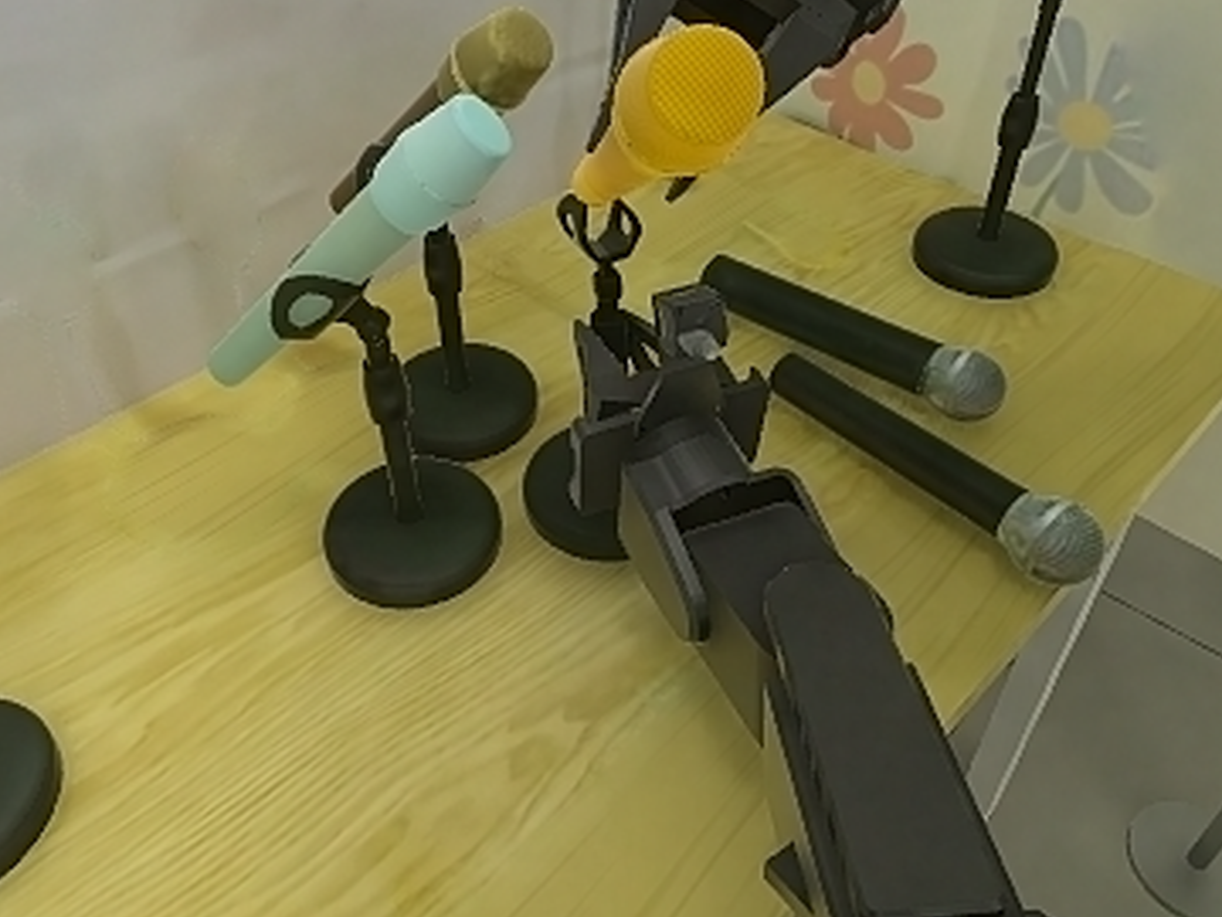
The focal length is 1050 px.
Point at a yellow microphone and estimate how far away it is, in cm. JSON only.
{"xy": [700, 103], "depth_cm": 31.4}
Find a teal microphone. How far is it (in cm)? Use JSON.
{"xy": [473, 144], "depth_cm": 44.7}
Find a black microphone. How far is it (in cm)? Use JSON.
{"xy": [863, 422], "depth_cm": 66.6}
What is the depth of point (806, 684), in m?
0.375
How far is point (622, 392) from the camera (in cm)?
51.6
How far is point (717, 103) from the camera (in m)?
0.315
